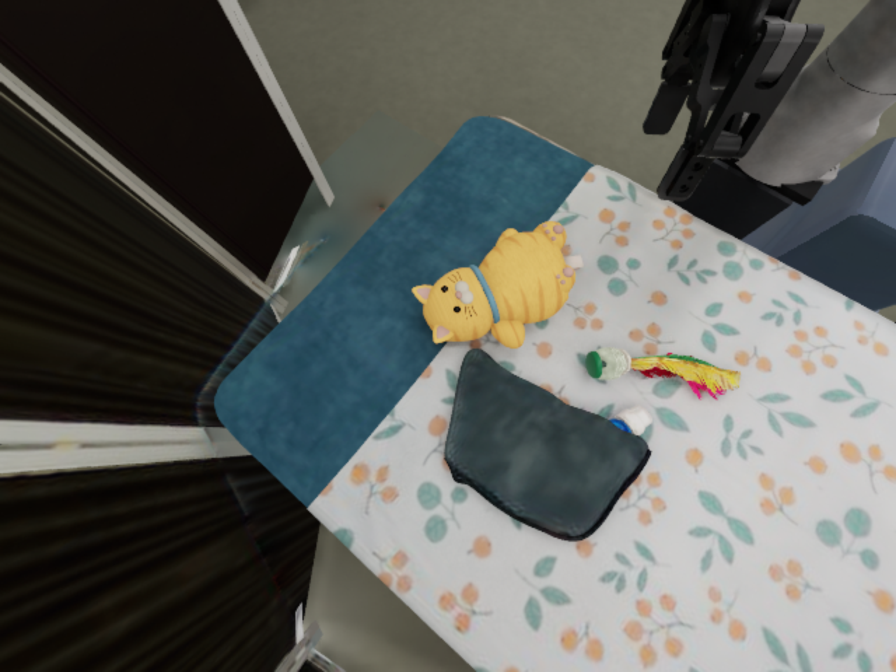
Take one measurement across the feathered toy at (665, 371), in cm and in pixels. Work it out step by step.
Physical size ≈ 19.8 cm
Edge pixels: (586, 356), (738, 386)
Size in pixels = √((738 − 586)² + (386 − 356)²) = 155 px
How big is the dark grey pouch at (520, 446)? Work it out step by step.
Physical size ≈ 22.6 cm
Edge pixels: (452, 409), (617, 499)
Size in pixels = √((617 − 452)² + (499 − 409)²) = 188 px
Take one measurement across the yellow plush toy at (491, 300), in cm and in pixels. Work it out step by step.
Physical size ≈ 19.4 cm
Edge pixels: (432, 338), (562, 257)
Size in pixels = √((562 − 432)² + (338 − 257)²) = 153 px
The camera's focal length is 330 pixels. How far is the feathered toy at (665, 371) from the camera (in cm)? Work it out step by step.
Depth = focal length × physical size / size in pixels = 330 × 19.8 / 155 = 42.2 cm
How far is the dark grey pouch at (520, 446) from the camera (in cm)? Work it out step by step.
Depth = focal length × physical size / size in pixels = 330 × 22.6 / 188 = 39.7 cm
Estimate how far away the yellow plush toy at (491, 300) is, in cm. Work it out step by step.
Depth = focal length × physical size / size in pixels = 330 × 19.4 / 153 = 41.8 cm
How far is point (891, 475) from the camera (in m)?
0.42
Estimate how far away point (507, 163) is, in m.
0.58
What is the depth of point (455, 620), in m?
0.39
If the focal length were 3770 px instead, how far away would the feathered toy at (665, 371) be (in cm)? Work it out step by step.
Depth = focal length × physical size / size in pixels = 3770 × 19.8 / 155 = 481.6 cm
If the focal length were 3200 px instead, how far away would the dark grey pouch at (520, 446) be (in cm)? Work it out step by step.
Depth = focal length × physical size / size in pixels = 3200 × 22.6 / 188 = 384.7 cm
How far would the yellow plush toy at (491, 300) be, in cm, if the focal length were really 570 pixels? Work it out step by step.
Depth = focal length × physical size / size in pixels = 570 × 19.4 / 153 = 72.3 cm
